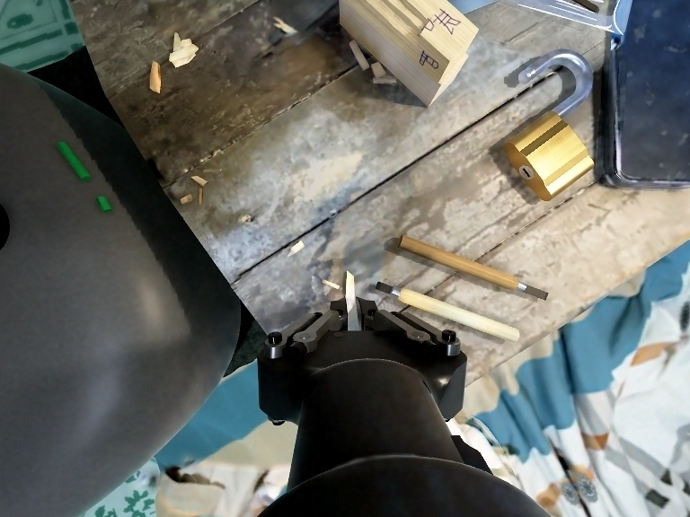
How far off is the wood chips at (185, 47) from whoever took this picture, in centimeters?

23.4cm.

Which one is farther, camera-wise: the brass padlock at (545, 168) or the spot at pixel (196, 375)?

The spot at pixel (196, 375).

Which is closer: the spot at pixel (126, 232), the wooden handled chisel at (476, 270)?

The wooden handled chisel at (476, 270).

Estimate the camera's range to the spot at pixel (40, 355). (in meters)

0.241m.

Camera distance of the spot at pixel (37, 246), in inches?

9.6in.

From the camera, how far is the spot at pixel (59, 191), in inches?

10.0in.

